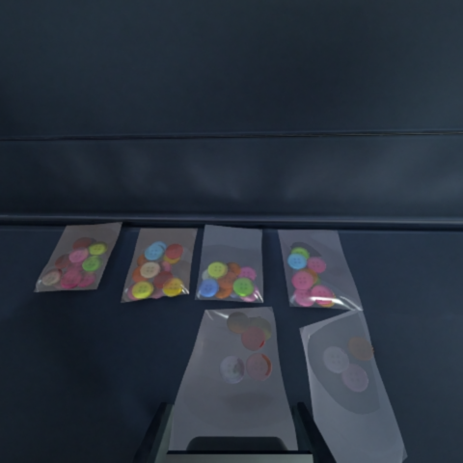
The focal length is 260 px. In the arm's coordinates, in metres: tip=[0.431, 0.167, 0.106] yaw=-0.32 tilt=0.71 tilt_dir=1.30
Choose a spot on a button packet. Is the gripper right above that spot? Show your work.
Button packet: at (160, 269)
Spot straight below the gripper: (233, 426)
Gap right in the picture ≈ -0.054 m
Gap up in the picture ≈ 0.096 m
Picture right, in the arm's axes = (cos(yaw), sin(yaw)) = (cos(-0.32), sin(-0.32)) = (0.949, -0.315)
Picture up, in the arm's axes = (-sin(yaw), cos(yaw)) = (0.315, 0.949)
Move = gap right × picture right + gap up × picture up = -0.054 × (0.949, -0.315) + 0.096 × (0.315, 0.949) = (-0.021, 0.108) m
Target = tip + move = (0.431, 0.167) + (-0.021, 0.108) = (0.410, 0.275) m
Distance to move = √((-0.021)² + 0.108²) = 0.110 m
Lined up (within 0.02 m)? 0.110 ≥ 0.02, so no
